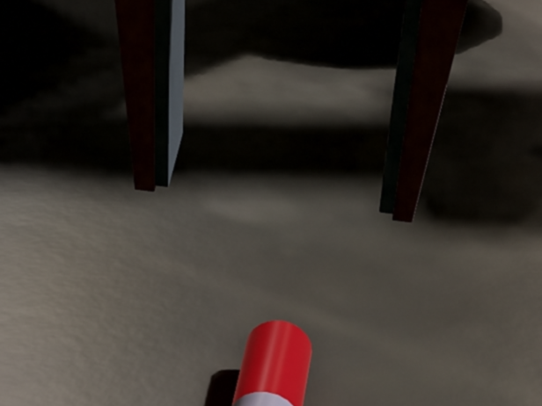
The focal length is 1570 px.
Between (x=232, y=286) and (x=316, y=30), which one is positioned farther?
(x=316, y=30)

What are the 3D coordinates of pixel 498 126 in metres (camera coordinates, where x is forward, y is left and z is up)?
(0.554, -0.080, 0.027)

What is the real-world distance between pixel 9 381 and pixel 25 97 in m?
0.162

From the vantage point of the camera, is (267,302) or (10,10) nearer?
(267,302)

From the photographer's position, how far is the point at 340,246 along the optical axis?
1.575 feet

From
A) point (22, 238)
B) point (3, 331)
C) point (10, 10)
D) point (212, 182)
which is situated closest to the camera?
point (3, 331)

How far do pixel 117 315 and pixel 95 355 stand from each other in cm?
1.9

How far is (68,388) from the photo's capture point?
0.413 metres

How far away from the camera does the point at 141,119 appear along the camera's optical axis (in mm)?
329

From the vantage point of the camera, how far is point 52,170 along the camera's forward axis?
50.9 centimetres

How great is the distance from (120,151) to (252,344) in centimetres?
13.4

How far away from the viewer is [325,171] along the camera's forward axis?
0.519 metres

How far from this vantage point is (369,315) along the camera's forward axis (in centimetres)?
45.0

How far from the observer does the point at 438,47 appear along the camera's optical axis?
1.010 feet

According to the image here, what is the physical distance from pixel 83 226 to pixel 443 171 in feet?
0.405

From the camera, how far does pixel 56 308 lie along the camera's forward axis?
0.444 meters

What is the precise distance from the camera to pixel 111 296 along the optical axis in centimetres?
45.0

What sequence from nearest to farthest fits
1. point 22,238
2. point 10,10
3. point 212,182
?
point 22,238
point 212,182
point 10,10

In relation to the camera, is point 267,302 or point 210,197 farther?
point 210,197

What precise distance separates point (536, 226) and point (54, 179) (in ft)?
0.505

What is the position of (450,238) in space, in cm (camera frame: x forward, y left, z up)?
(48.8, -5.5, -1.1)

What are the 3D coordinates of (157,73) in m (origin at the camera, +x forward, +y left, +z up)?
(0.322, 0.023, 0.027)

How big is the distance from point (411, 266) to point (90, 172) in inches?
4.37
